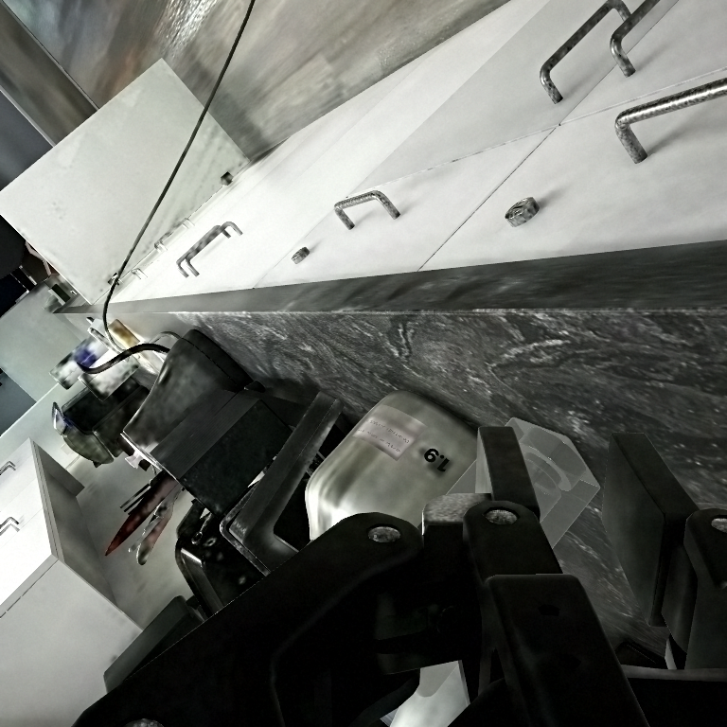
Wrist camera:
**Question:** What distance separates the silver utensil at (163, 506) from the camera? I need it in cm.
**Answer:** 87.9 cm.

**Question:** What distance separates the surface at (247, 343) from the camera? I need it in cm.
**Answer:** 89.6 cm.

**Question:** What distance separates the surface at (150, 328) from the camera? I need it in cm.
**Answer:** 144.8 cm.

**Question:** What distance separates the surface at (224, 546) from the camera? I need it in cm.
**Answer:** 77.1 cm.

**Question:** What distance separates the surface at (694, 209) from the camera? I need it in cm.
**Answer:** 34.9 cm.

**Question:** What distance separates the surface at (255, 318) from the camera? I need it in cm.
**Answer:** 77.3 cm.

